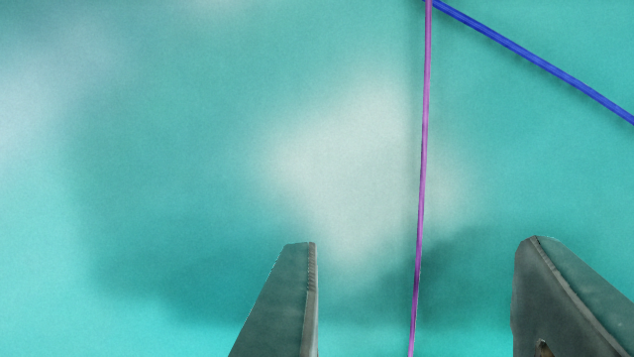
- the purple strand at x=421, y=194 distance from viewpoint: 10.5 centimeters.
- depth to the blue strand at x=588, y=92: 9.7 centimeters.
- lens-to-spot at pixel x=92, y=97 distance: 10.3 centimeters.
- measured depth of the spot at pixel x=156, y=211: 11.1 centimeters.
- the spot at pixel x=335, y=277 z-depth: 11.5 centimeters.
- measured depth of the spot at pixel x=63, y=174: 10.8 centimeters.
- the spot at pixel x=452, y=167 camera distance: 10.6 centimeters.
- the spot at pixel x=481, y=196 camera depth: 10.8 centimeters.
